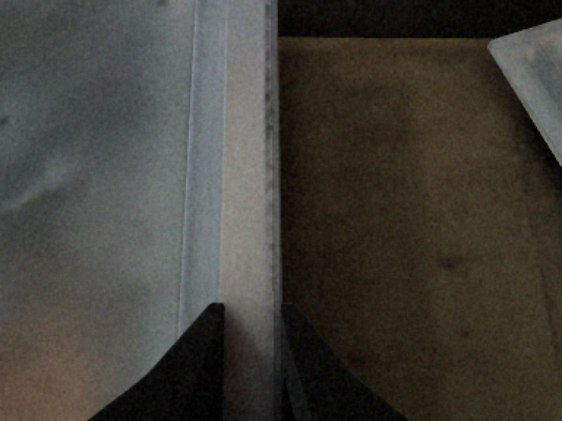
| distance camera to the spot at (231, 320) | 93mm |
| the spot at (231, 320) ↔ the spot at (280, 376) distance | 14mm |
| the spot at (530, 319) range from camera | 154mm |
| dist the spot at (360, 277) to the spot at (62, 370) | 94mm |
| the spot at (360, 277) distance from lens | 158mm |
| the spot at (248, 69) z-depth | 111mm |
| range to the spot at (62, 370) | 108mm |
